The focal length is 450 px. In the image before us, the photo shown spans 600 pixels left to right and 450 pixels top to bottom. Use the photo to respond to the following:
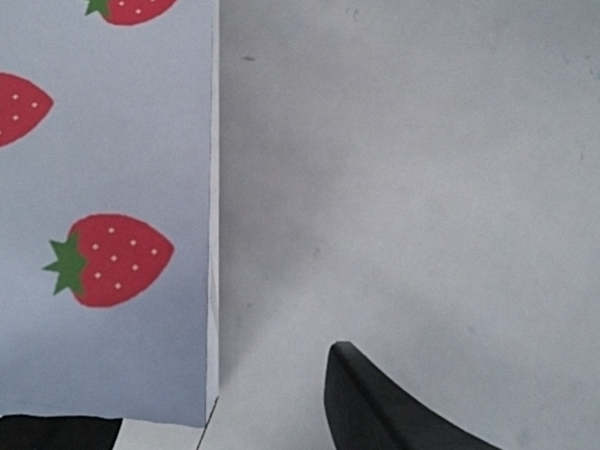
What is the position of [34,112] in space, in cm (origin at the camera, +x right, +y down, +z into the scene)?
(-4.9, -2.1, 7.9)

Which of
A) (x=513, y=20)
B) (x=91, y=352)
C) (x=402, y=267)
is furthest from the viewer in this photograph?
(x=513, y=20)

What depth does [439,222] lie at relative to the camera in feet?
0.759

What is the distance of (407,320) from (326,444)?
66mm

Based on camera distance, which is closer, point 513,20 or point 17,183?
point 17,183

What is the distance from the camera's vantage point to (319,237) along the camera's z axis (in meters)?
0.218

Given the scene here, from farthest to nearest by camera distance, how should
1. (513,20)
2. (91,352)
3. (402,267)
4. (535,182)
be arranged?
(513,20), (535,182), (402,267), (91,352)

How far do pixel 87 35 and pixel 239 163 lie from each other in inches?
5.42

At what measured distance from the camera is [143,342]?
2.73 inches

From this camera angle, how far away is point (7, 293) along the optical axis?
6.8 cm

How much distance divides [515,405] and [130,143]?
8.01 inches

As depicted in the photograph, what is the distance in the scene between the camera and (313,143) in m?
0.234

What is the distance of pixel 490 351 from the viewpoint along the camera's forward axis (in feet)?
0.703

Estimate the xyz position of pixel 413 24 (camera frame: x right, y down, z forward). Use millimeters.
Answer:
(62, -112, 269)

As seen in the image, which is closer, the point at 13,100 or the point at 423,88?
the point at 13,100

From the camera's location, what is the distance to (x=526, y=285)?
22.8 centimetres

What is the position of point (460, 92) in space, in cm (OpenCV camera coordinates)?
(8.5, -7.1, 25.9)

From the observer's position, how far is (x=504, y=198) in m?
0.242

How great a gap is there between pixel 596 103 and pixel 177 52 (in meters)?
0.262

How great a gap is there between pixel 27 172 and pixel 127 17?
37 mm

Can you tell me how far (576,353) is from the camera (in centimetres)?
22.1

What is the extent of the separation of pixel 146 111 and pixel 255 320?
0.439ft
